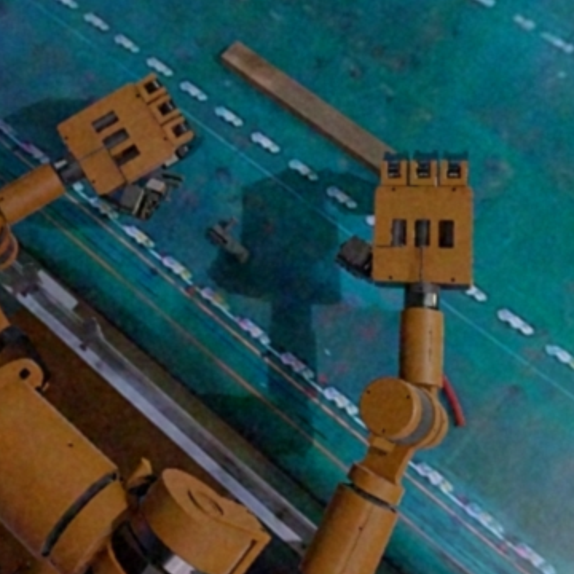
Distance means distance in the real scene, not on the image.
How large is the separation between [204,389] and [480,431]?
377 millimetres

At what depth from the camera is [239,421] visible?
52.83 inches

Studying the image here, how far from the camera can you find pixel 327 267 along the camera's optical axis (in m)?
1.418

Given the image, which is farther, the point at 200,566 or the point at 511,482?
the point at 511,482

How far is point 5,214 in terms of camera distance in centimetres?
121.8

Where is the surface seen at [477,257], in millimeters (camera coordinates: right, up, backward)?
(276, 47, -1435)

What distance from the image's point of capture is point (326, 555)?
1.073 meters

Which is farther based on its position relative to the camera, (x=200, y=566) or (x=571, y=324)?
(x=571, y=324)

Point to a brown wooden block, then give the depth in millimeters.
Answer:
(268, 75), 1509 millimeters

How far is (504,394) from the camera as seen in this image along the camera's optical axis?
4.469 ft

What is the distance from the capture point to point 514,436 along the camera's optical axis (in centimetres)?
134.2

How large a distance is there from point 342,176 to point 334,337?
262 millimetres

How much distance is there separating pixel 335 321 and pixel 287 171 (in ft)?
0.832

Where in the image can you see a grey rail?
(286,525)

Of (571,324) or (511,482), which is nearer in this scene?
(511,482)

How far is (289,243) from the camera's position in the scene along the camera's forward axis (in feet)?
4.690

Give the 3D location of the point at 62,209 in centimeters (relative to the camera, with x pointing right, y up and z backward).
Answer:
(-34.9, 11.9, -143.3)

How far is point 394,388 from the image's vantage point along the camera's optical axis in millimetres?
1062

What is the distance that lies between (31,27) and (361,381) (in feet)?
2.685
